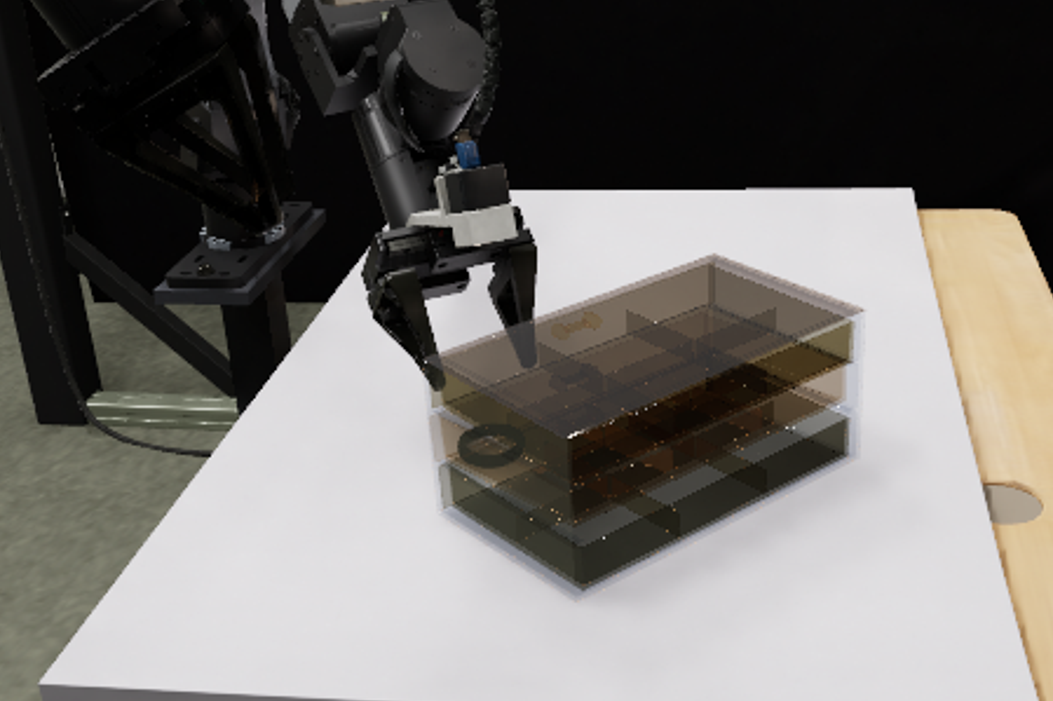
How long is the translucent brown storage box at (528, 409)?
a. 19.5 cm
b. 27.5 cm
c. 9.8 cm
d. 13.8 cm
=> b
